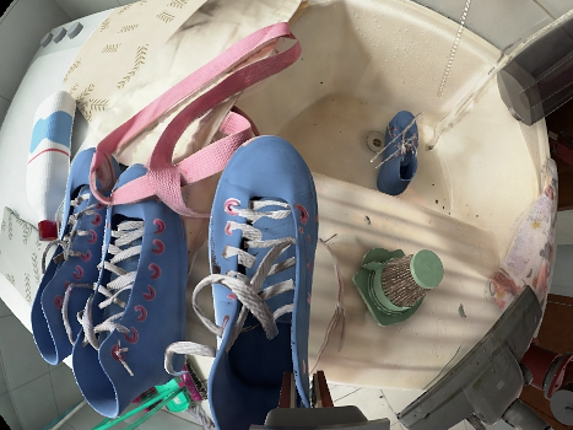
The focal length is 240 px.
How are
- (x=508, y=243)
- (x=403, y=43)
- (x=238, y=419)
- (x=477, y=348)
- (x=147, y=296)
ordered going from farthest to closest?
(x=403, y=43) > (x=508, y=243) > (x=477, y=348) > (x=147, y=296) > (x=238, y=419)

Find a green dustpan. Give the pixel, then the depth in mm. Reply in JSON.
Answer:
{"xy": [177, 404], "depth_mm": 991}

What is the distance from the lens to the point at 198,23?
0.268 meters

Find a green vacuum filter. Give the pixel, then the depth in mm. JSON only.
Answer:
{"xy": [406, 281], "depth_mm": 221}

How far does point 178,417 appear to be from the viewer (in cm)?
99.5

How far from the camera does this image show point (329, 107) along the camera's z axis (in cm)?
53.3

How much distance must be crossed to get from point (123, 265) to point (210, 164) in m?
0.124

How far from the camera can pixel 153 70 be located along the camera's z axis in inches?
10.45

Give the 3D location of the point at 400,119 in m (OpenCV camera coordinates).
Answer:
(0.257, -0.217, 0.484)

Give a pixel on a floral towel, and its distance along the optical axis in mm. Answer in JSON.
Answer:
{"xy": [524, 256], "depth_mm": 262}

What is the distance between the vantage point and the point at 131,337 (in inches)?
5.81

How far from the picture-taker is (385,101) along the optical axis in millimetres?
510

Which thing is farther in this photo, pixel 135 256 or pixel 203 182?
pixel 203 182

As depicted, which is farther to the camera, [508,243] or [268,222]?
[508,243]

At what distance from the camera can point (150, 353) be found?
0.512 feet

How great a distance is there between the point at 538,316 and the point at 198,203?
50.0 cm

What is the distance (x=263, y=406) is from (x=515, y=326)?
328mm

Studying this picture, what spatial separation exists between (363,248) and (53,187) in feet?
1.404

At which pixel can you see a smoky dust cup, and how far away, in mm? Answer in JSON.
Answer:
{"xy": [534, 85], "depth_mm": 192}

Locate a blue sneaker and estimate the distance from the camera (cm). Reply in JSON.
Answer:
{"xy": [276, 256], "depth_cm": 14.2}

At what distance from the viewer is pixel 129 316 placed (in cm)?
15.7

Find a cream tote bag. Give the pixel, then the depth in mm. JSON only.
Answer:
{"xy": [147, 85], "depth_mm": 263}

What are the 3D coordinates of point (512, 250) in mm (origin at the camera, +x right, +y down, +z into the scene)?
(387, 60, 289)
